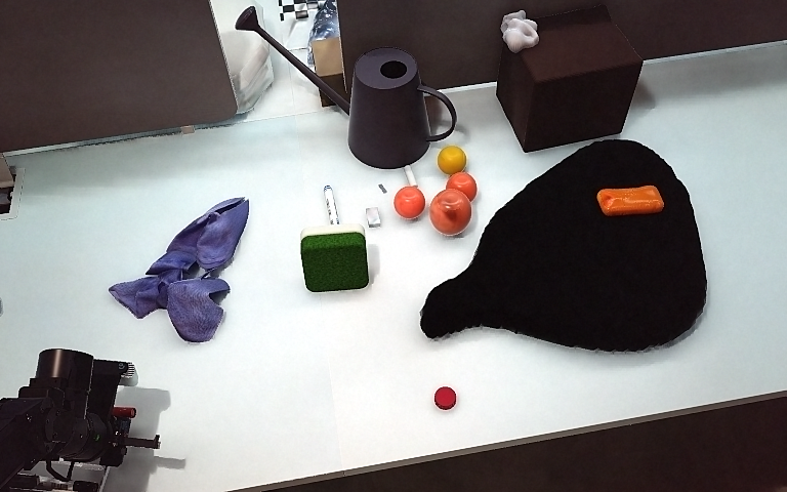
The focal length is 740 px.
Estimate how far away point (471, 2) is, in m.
1.263
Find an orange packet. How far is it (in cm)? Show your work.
Location: (612, 207)
Edge pixels: (598, 203), (661, 198)
Apparent size = √((661 − 598)² + (203 − 198)²) = 63 px
Physical size ≈ 9.8 cm
Depth = focal length × physical size / apparent size = 740 × 9.8 / 63 = 115.1 cm
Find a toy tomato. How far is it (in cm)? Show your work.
Location: (415, 204)
Edge pixels: (409, 186), (409, 219)
Apparent size = 219 − 186 = 33 px
Physical size ≈ 5.4 cm
Depth = focal length × physical size / apparent size = 740 × 5.4 / 33 = 121.1 cm
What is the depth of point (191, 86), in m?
1.303
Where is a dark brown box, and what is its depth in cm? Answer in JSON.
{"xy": [566, 80], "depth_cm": 121.2}
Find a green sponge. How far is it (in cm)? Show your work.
Location: (345, 269)
Edge pixels: (331, 224), (336, 291)
Apparent size = √((336 − 331)² + (291 − 224)²) = 67 px
Physical size ≈ 11.0 cm
Depth = focal length × physical size / apparent size = 740 × 11.0 / 67 = 121.5 cm
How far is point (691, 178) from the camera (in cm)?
128.8
